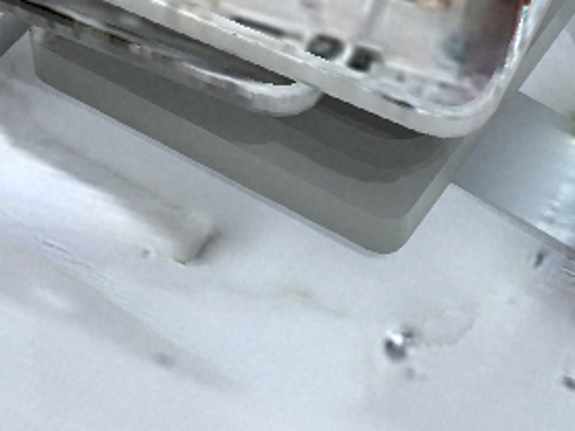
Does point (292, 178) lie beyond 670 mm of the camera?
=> no
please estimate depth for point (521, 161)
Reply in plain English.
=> Its depth is about 322 mm.
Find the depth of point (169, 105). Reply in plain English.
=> Approximately 313 mm.
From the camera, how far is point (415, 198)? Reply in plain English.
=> About 304 mm.
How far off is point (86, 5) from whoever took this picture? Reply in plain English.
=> It's roughly 297 mm from the lens.
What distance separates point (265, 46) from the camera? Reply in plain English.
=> Somewhere near 285 mm.
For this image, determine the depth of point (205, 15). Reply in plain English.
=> Maybe 288 mm.
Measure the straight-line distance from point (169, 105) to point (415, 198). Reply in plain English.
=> Around 43 mm, point to point.
